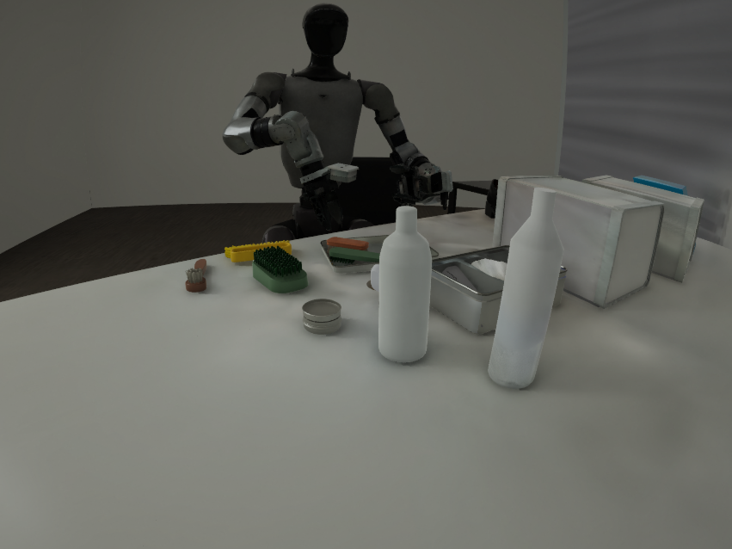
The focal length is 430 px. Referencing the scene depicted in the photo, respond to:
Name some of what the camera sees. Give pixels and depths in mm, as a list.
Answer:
- white bottle (519, 335): 452 mm
- green scrub brush (269, 269): 720 mm

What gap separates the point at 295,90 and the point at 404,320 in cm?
71.6

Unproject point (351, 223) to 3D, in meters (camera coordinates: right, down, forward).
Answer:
(-0.041, -0.144, 1.204)

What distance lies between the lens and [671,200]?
79.9 cm

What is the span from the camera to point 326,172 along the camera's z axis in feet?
2.739

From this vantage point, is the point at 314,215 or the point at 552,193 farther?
the point at 314,215

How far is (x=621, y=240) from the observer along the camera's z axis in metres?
0.649

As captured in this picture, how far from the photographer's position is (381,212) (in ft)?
6.033

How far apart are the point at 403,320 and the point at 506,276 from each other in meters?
0.130

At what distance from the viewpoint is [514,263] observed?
437mm

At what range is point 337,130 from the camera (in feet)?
3.383

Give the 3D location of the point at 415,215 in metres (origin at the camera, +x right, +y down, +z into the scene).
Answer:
(0.056, -0.066, 0.482)

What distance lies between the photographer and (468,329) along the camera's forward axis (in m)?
0.608

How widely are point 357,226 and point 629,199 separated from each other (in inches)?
27.84

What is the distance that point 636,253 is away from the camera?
70.4cm

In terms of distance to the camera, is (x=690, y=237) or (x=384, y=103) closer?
(x=690, y=237)

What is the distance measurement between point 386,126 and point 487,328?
0.679m

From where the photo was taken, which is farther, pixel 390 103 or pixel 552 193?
pixel 390 103
